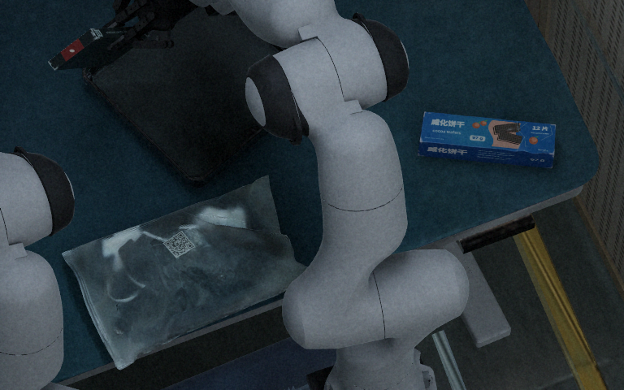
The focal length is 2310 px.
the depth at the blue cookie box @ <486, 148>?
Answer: 3.60 meters.
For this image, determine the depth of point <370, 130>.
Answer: 2.96 meters.
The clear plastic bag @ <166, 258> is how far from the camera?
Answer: 3.49 meters.
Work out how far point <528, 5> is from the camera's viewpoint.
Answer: 4.19 meters.
